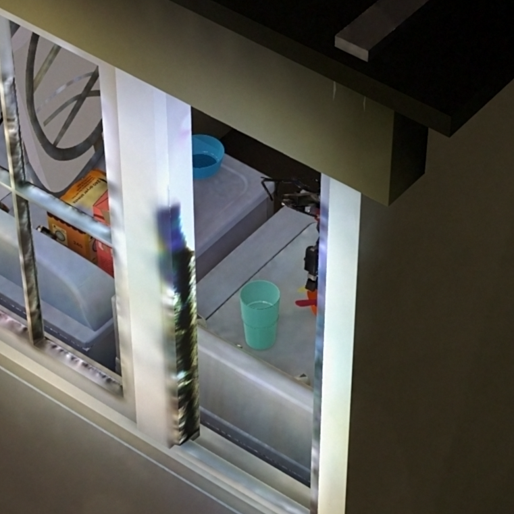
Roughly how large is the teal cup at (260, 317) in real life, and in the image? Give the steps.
Real size ≈ 15.4 cm
Edges: (260, 280), (260, 349)
Apparent size = 349 − 280 = 69 px
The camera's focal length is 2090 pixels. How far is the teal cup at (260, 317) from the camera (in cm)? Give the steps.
Depth = focal length × real size ÷ apparent size = 2090 × 15.4 ÷ 69 = 466.5 cm
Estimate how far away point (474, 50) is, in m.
3.07
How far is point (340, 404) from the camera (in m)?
3.60
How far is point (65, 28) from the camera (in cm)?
347.6
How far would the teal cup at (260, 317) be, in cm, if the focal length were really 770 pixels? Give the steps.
Depth = focal length × real size ÷ apparent size = 770 × 15.4 ÷ 69 = 171.9 cm
